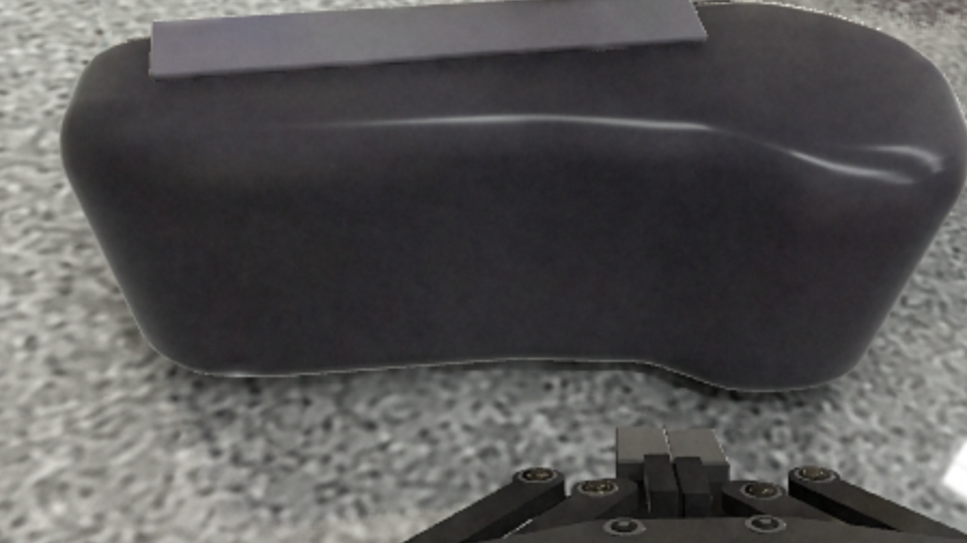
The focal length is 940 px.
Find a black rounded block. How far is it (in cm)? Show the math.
Pixel: (436, 177)
Opposite edges: (64, 171), (960, 197)
Apparent size = √((960 − 64)² + (197 − 171)²) = 896 px
Actual size ≈ 15.6 cm
Distance = focal length × actual size / apparent size = 940 × 15.6 / 896 = 16.4 cm
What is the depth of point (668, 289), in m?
0.199
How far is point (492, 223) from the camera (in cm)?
17.9
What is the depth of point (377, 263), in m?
0.183
